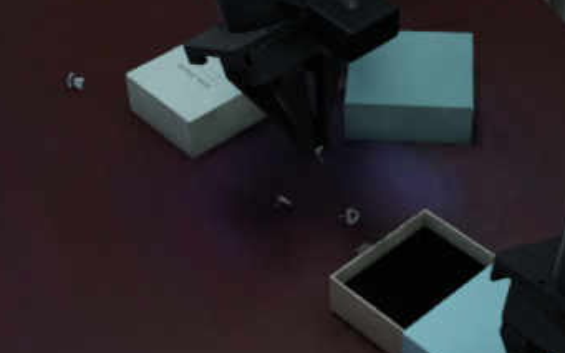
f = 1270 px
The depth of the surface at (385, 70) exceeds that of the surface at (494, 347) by 203 millimeters.
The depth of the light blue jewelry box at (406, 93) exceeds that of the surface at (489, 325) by 169 millimeters.
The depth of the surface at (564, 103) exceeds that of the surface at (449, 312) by 199 millimeters.
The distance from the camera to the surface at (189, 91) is 943 millimeters.
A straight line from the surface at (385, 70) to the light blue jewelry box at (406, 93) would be 32 millimeters long.
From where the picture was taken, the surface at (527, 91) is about 984 millimeters away.
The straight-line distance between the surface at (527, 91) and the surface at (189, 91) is 262 millimeters.
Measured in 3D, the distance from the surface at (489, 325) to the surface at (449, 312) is 25 millimeters.
